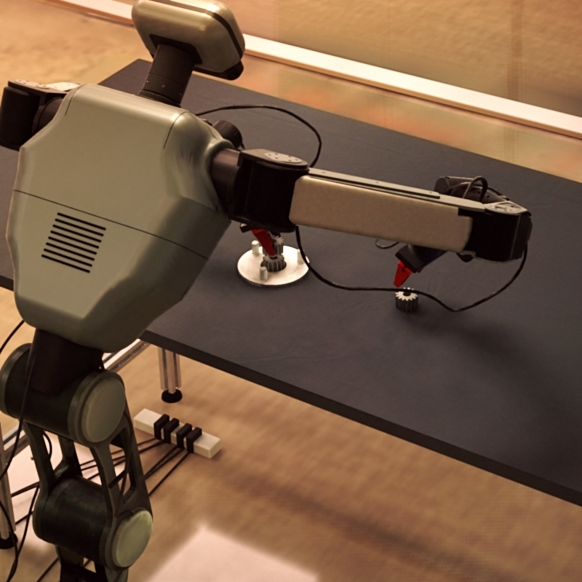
Farther one, the spot at pixel (36, 174) or the spot at pixel (301, 295)?

The spot at pixel (301, 295).

I'd like the distance from the camera to the spot at pixel (80, 255). Roughly is fine. Don't use digits.

Two hundred fifty-six centimetres.

Tell me how far into the scene the spot at pixel (337, 331) sits, measured from the camera. Roughly is fine. Don't use digits.

Three hundred two centimetres.

The spot at pixel (47, 344) or the spot at pixel (363, 332): which one is farther away from the camera?

The spot at pixel (363, 332).

depth of the spot at pixel (212, 421)
Roughly is fine. Don't use digits.

Four hundred twenty-four centimetres.

Estimate the true distance between the spot at pixel (212, 421) and the spot at pixel (36, 174). Roughly is fine. Don't use digits.

One hundred seventy-one centimetres.

